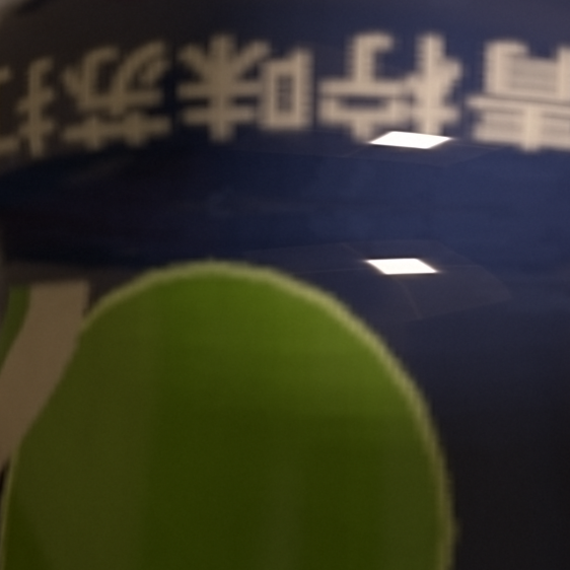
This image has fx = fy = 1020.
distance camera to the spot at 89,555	5 cm.
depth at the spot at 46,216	6 cm.
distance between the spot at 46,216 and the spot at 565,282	3 cm.
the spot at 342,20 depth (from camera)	5 cm.
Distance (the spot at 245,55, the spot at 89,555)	3 cm.
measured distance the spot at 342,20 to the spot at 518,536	3 cm.
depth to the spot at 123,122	5 cm.
